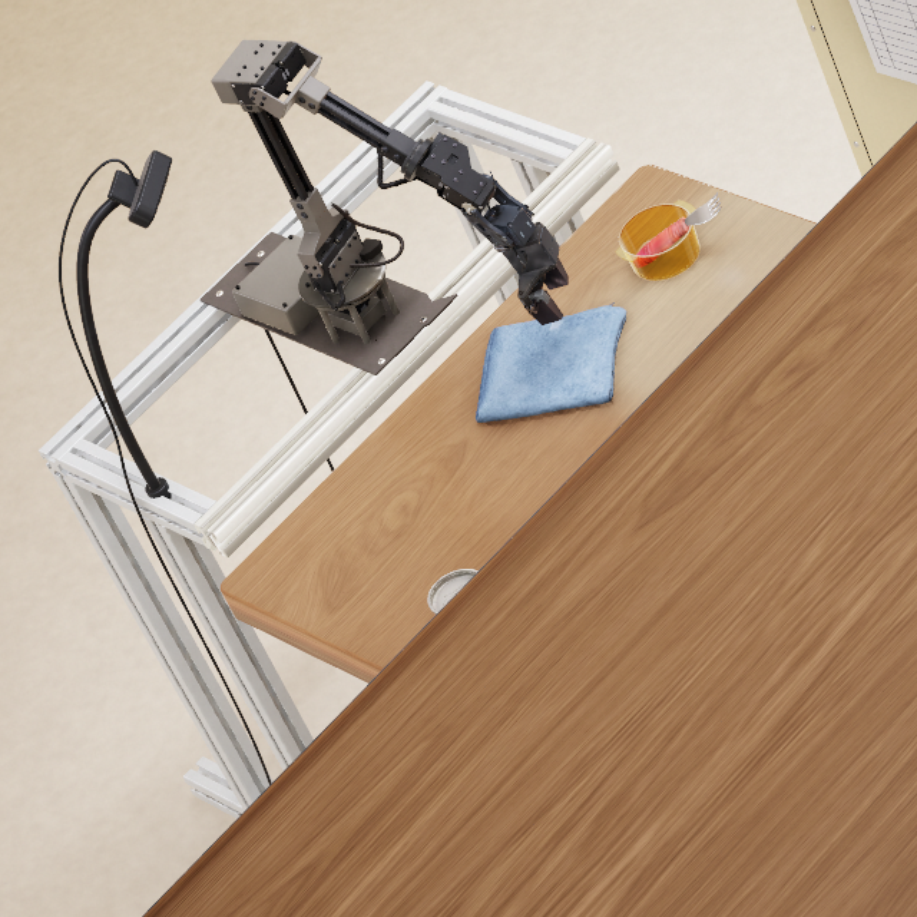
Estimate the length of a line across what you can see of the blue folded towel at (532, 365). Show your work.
Physical size: about 15.1 cm
Endpoints: (483, 374), (615, 352)
Apparent size = sqrt((615 - 483)^2 + (374 - 352)^2) = 134 px
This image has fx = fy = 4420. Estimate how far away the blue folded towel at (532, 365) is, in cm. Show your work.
Depth = focal length * physical size / apparent size = 4420 * 15.1 / 134 = 498.1 cm
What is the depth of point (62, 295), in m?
4.675
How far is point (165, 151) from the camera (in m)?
6.417
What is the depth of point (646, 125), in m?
6.100
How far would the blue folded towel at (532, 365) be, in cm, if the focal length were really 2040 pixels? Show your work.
Depth = focal length * physical size / apparent size = 2040 * 15.1 / 134 = 229.9 cm
